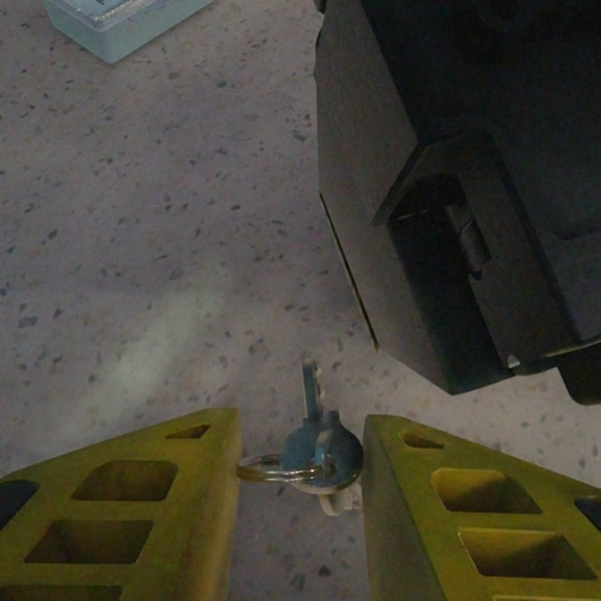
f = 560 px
Q: Tell me how far into the scene the keys at (326, 444) sits, measured from the camera.
[a] 15.5 centimetres
[b] 8.9 centimetres
A: [b] 8.9 centimetres
Q: Let me check the distance from pixel (49, 94) to the keys at (326, 444).
[a] 16.4 centimetres
[b] 9.0 centimetres
[c] 5.0 centimetres
A: [a] 16.4 centimetres
Q: Determine the additional camera distance of pixel (282, 413) over pixel (466, 325).
[a] 5.8 centimetres
[b] 12.4 centimetres
A: [a] 5.8 centimetres
